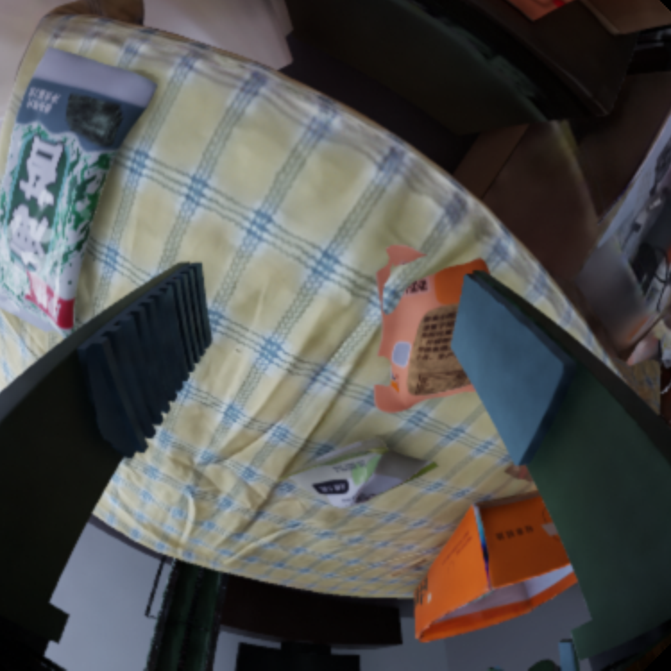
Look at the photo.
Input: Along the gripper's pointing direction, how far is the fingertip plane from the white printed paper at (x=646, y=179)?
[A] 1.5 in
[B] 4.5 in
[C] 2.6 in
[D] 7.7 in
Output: D
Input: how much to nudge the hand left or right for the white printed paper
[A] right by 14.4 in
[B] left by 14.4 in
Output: A
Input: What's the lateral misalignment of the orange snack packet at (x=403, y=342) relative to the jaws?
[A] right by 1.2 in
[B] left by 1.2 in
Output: A
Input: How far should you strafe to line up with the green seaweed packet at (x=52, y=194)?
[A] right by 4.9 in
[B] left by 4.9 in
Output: B
